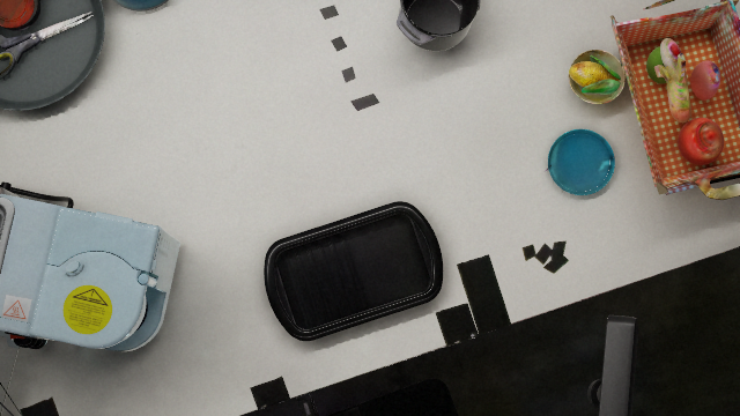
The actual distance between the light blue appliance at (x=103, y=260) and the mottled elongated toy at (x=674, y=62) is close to 0.84 metres.
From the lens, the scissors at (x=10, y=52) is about 2.11 metres away.
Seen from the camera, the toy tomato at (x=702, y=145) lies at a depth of 2.00 metres.
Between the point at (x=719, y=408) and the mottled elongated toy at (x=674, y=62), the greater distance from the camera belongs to the point at (x=719, y=408).
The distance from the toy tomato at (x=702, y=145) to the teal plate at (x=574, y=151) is 0.19 metres.
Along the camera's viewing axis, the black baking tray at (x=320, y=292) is 2.07 metres out.
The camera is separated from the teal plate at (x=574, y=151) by 2.09 metres.
